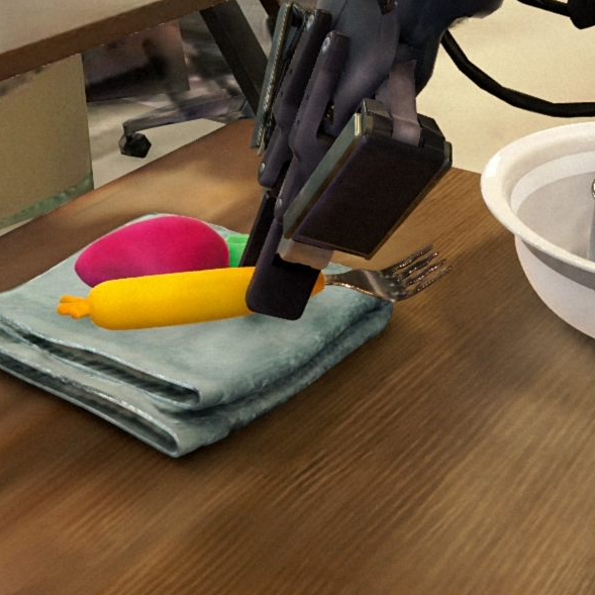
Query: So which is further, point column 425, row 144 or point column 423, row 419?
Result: point column 423, row 419
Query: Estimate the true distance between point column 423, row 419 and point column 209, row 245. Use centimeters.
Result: 13.5cm
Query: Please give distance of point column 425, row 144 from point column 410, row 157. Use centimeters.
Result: 0.6cm
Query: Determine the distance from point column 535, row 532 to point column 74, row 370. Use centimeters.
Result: 22.8cm
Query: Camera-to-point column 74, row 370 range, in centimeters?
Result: 54.8cm
